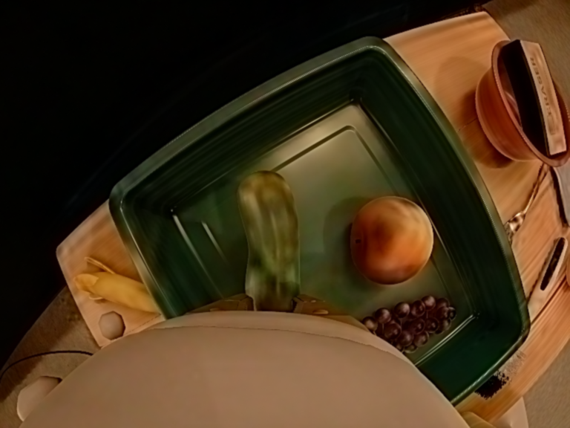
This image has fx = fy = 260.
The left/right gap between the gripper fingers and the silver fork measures 12 in right.
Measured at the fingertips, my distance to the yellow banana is 6 in.
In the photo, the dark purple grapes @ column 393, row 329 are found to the right of the gripper.
